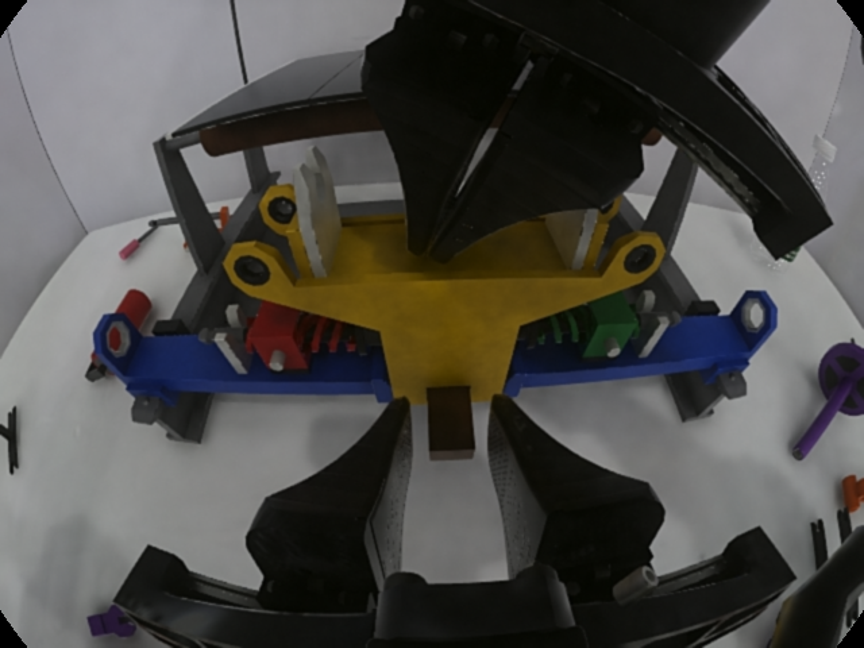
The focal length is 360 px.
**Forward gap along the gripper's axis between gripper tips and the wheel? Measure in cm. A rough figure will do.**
around 4 centimeters

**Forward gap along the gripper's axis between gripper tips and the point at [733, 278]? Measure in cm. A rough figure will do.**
around 18 centimeters

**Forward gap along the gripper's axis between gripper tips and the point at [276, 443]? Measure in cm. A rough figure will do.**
around 5 centimeters

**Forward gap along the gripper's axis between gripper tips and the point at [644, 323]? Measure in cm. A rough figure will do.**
around 4 centimeters

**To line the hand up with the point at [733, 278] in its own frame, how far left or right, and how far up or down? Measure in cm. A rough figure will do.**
right by 31 centimeters, then up by 2 centimeters

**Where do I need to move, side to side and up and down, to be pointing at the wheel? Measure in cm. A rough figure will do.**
right by 35 centimeters, then down by 4 centimeters

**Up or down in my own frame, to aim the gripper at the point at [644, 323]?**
up

